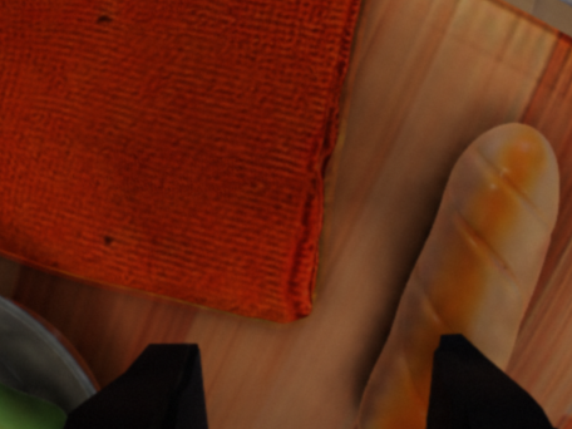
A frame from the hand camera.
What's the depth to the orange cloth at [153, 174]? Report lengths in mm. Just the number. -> 162
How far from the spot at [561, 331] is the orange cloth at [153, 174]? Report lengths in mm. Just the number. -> 129
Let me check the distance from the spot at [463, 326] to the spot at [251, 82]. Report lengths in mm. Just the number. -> 84
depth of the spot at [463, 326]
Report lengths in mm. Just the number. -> 138
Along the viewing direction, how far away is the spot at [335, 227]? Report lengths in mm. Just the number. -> 164
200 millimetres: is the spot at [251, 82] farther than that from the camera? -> no
